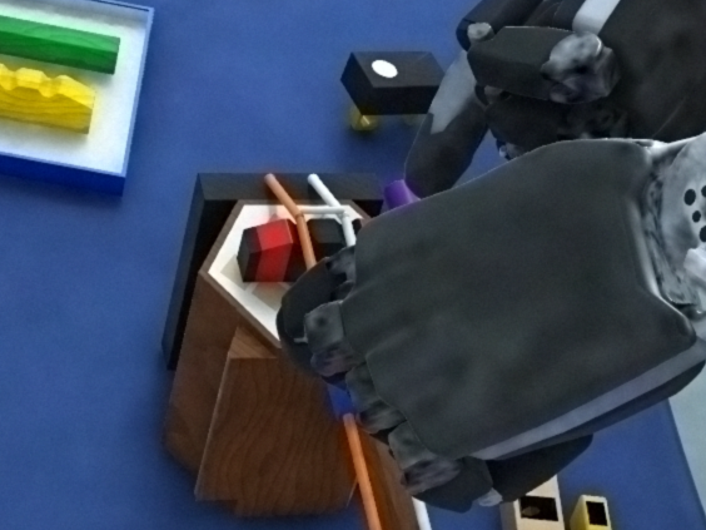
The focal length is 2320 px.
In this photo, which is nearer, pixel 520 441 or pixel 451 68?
pixel 520 441

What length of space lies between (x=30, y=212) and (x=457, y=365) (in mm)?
347

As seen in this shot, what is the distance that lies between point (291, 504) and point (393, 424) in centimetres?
19.1

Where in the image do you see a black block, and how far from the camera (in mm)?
[376,84], 965 mm

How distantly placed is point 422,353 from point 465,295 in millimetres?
19

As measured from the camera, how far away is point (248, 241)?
0.779m

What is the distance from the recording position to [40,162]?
92.2 cm

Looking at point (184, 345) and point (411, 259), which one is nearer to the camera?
point (411, 259)

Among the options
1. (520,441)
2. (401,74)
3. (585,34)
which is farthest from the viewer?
(401,74)

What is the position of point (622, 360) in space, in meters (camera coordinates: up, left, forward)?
(-0.024, -0.069, 0.591)

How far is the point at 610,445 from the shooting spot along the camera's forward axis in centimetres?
89.1

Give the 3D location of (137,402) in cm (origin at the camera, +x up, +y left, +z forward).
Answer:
(-5.1, 8.0, 85.6)

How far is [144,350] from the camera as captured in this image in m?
0.876

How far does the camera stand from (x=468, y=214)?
0.618 meters

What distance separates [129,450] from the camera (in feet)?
2.750

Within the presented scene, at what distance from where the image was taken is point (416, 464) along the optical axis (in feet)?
2.041

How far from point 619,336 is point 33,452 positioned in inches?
11.92

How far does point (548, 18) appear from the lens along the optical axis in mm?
757

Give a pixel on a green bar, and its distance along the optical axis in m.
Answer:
(69, 44), 0.970 m
